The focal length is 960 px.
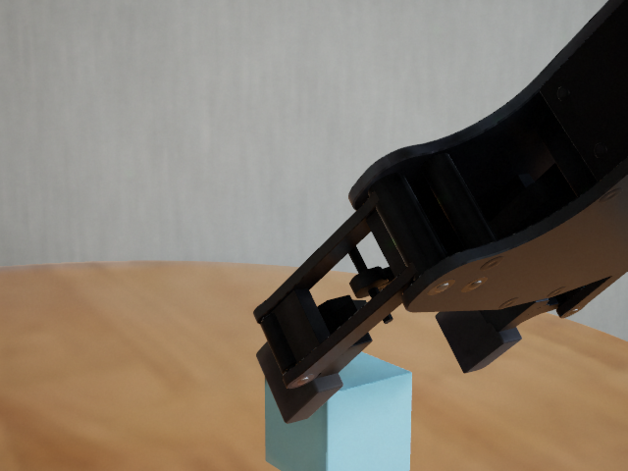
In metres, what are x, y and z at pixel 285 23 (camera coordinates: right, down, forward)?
(-0.020, -0.150, 0.674)

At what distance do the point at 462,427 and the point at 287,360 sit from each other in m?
0.206

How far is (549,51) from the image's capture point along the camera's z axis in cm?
71.8

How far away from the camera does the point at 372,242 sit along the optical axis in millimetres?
718

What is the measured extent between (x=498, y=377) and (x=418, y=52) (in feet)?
1.067

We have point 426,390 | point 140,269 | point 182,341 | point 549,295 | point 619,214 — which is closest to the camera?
point 619,214

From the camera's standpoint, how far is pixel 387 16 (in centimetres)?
68.8

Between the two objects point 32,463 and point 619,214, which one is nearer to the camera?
point 619,214

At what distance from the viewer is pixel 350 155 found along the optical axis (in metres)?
0.702

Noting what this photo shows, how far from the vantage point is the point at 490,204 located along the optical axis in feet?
0.679

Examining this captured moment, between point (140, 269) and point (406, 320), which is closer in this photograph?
point (406, 320)

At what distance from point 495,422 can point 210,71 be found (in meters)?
0.371

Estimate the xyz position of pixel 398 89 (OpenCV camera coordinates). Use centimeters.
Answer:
(6.2, -10.7, 70.0)

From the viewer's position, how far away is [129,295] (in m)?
0.583

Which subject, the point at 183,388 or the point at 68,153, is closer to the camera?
the point at 183,388

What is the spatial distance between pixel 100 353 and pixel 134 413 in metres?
0.085

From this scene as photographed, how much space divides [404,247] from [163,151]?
524 millimetres

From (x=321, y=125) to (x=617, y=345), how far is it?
0.948ft

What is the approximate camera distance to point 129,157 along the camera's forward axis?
0.670 m

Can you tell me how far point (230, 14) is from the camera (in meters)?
0.665

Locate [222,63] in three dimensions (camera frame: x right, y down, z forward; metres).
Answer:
(-0.064, -0.121, 0.671)

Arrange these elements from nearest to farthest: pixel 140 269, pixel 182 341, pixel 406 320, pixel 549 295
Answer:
pixel 549 295 < pixel 182 341 < pixel 406 320 < pixel 140 269

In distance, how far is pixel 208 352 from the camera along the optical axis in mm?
475
